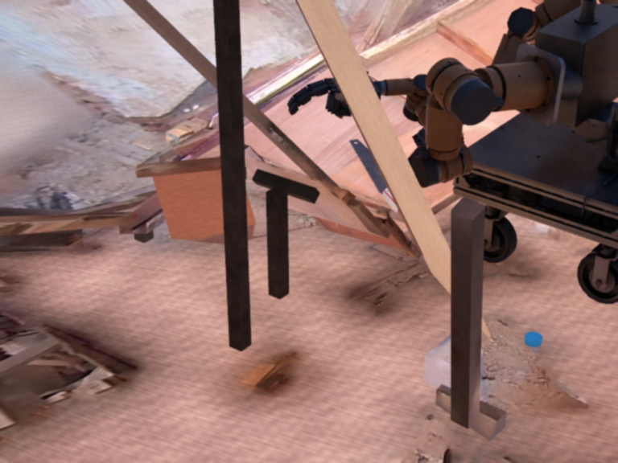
What's the difference between how far pixel [360, 156] is and how far pixel [319, 38] is from the camera? In m, please.
0.96 m
Of pixel [540, 24] and pixel [427, 219], which one is farther from the camera?
Pixel [540, 24]
distance the light tan wooden board near [337, 51] and pixel [569, 67]
In m, please.
0.73 m
